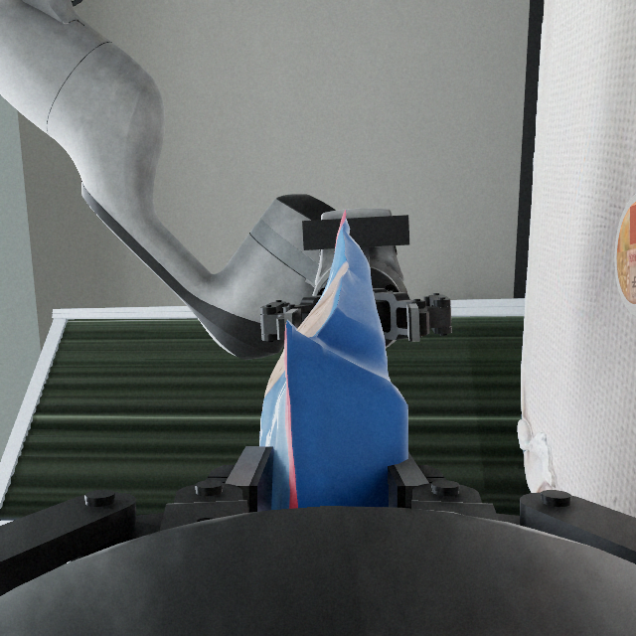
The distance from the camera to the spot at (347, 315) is 7.7 inches.
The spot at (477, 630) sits 0.9 inches from the camera.
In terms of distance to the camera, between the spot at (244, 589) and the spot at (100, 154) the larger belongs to the spot at (100, 154).
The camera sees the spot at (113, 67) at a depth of 24.1 inches.
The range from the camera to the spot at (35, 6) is 23.9 inches.
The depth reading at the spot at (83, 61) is 23.7 inches.
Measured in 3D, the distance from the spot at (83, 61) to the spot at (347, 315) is 20.4 inches.
